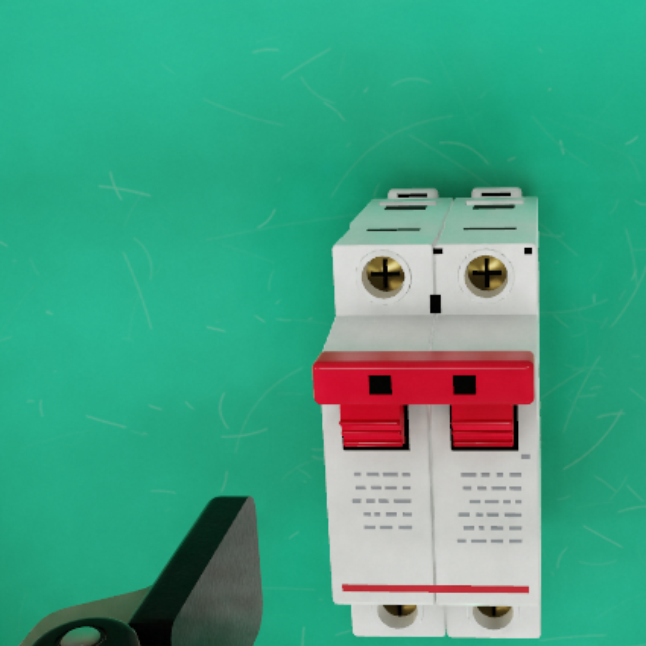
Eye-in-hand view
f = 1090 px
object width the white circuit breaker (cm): 4
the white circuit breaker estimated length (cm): 9
